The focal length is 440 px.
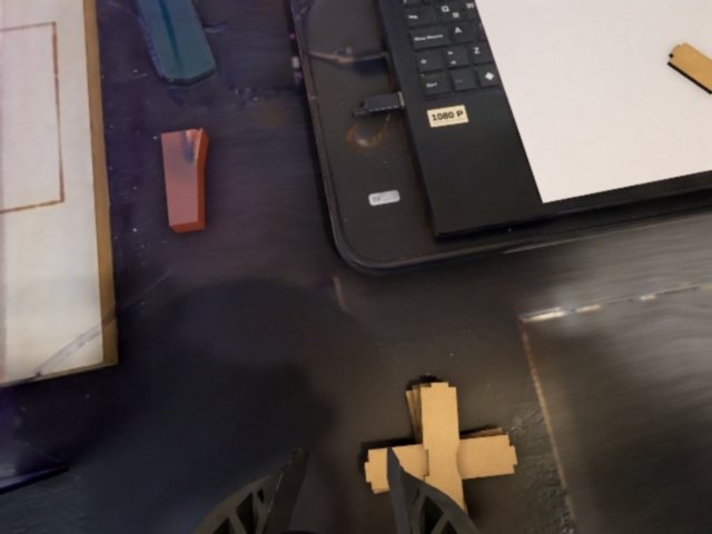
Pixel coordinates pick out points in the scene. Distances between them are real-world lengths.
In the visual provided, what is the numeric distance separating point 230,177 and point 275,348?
0.411ft

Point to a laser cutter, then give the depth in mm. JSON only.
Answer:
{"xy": [3, 488], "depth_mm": 212}

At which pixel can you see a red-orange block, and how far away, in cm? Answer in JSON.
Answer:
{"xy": [184, 169], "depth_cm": 29.5}

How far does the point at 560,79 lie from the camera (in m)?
0.30

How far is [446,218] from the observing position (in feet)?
0.89

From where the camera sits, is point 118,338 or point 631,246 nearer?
point 118,338

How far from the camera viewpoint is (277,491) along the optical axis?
13.5cm

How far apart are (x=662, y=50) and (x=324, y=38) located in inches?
9.32

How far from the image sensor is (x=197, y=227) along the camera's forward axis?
0.30 m

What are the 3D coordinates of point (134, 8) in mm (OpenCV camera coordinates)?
(-174, -203, 344)

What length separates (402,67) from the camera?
0.30 m

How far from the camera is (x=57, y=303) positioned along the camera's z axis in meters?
0.27

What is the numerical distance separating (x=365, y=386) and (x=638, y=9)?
0.33 metres

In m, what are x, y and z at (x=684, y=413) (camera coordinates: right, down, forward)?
(0.211, 0.094, 0.282)

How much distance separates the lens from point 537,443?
0.28 m

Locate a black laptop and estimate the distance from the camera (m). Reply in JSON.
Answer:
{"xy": [431, 76], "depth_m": 0.296}

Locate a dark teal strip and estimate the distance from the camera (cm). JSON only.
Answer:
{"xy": [181, 33], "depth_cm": 33.2}

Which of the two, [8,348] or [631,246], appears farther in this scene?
[631,246]

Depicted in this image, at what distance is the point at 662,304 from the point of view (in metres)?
0.30

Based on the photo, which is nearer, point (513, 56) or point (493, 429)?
point (493, 429)

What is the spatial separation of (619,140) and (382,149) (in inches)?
6.08
